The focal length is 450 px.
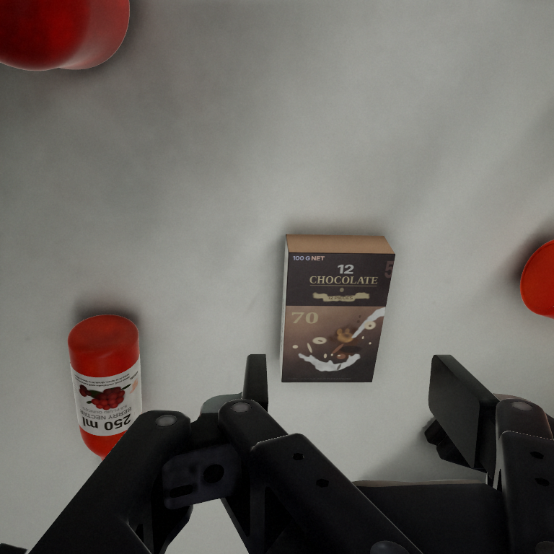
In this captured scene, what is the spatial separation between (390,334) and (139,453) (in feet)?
0.560

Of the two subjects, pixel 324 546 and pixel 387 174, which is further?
pixel 387 174

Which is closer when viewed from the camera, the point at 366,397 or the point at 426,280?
the point at 426,280

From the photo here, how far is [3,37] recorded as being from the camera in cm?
11.5

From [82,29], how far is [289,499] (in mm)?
130

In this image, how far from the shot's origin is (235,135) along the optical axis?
18.8 centimetres

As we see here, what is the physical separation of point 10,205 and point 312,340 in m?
0.149

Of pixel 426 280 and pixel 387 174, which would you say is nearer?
pixel 387 174

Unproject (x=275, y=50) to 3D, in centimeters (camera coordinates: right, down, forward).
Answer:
(-0.1, -8.7, 17.3)

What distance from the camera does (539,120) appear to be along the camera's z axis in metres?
0.190

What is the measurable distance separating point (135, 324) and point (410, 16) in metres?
0.184

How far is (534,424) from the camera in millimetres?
110

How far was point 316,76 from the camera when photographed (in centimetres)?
17.8

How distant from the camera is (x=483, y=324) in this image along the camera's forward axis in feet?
0.790

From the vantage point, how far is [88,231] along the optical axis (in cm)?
20.6

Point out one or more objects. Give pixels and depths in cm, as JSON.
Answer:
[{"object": "small brown box", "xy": [335, 301], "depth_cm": 20.6}, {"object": "red bottle", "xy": [108, 394], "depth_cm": 21.3}]

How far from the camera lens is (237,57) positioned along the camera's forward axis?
0.174 metres

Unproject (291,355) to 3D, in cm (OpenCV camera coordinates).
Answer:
(0.7, 3.8, 22.0)
